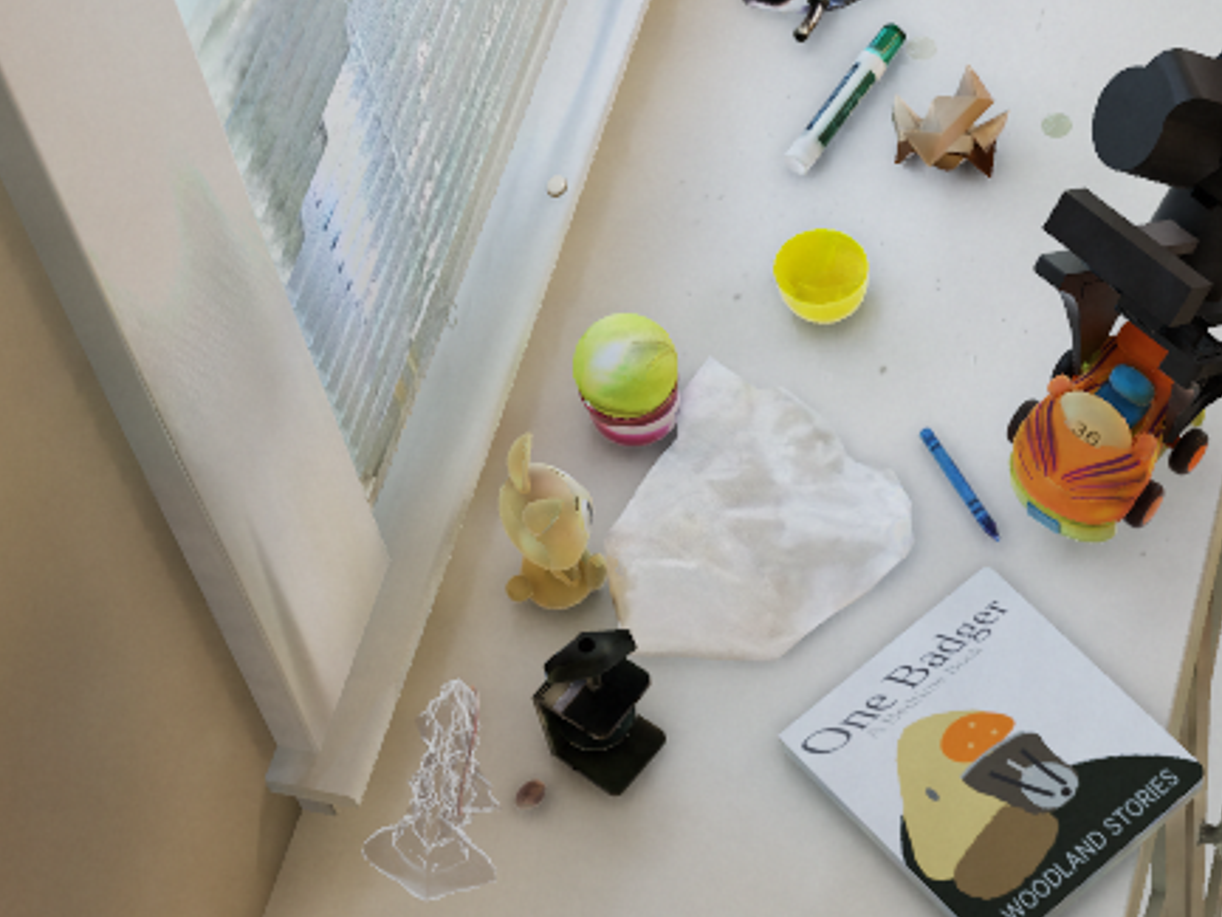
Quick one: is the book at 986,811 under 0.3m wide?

yes

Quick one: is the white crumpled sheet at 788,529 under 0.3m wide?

yes

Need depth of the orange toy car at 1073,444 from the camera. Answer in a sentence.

The orange toy car at 1073,444 sits about 1.97m away.

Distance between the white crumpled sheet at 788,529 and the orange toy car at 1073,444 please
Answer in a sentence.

The distance is about 0.18m.

